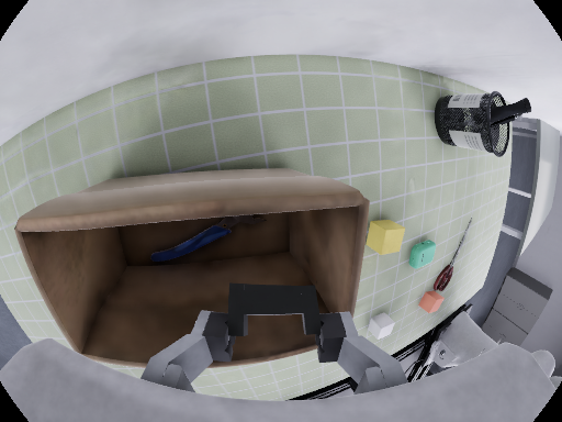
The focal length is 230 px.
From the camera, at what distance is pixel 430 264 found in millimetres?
356

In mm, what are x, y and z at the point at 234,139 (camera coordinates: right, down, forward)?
(-44, -68, 204)

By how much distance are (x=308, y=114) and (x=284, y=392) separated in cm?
49.4

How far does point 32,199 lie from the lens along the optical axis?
0.485 ft

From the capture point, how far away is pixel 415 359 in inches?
22.60

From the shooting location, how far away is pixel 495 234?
1.475 feet

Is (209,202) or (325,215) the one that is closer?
(209,202)

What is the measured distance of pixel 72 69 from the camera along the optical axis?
3.47 inches

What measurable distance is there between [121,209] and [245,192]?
0.054 m

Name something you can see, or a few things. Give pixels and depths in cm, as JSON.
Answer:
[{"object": "black mesh pen holder", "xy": [474, 104], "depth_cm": 19.1}, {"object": "orange block", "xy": [429, 302], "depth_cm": 36.4}, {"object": "black bracket", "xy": [274, 296], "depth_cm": 9.3}, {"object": "yellow block", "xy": [386, 230], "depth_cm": 24.7}]

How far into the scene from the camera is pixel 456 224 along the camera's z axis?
351 millimetres

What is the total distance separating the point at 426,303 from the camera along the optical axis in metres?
0.371

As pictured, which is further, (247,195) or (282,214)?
(282,214)

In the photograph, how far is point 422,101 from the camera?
0.819 ft

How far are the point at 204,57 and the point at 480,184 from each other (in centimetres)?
53.2

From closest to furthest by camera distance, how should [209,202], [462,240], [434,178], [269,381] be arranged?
[209,202], [434,178], [269,381], [462,240]

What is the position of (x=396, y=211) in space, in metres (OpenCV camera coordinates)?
(0.162, 0.001, 0.288)

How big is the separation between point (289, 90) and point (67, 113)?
23.5cm
